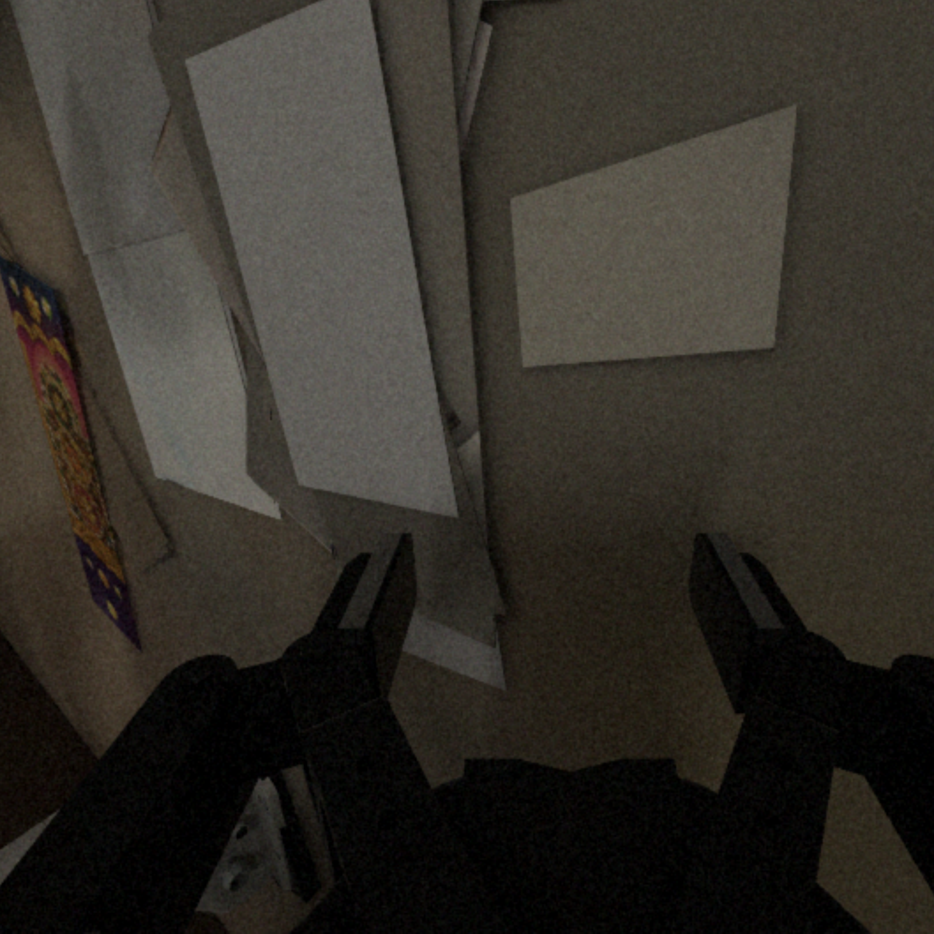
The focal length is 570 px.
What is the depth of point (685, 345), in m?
0.199
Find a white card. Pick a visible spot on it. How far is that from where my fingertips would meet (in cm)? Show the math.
Where the fingertips would meet: pixel (553, 560), depth ~ 14.8 cm
White card: pixel (346, 256), depth ~ 26.5 cm
Ahead = object depth - fingertip depth = 26.5 - 14.8 = 11.7 cm
Right of the fingertips ~ -9.2 cm
Down from the fingertips ~ -11.4 cm
Straight-line distance = sqrt(ahead**2 + right**2 + down**2) = sqrt(11.7**2 + (-9.2)**2 + (-11.4)**2) = 18.7 cm
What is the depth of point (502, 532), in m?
0.283
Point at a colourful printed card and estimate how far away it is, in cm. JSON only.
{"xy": [48, 355], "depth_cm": 56.9}
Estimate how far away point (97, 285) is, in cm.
46.0
